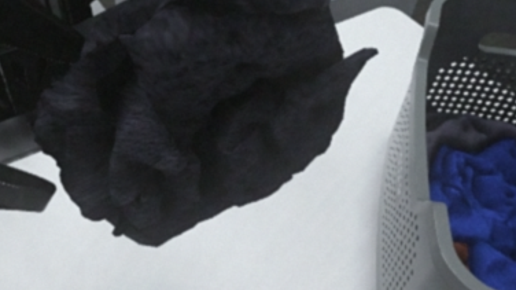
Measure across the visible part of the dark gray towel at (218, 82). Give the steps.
Real size: about 13.1 cm
Edges: (116, 9), (320, 155)
Size in pixels = sqrt((320 - 116)^2 + (155 - 9)^2) = 251 px
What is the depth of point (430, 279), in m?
0.367
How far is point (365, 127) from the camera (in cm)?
67.2
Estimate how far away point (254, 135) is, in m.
0.245
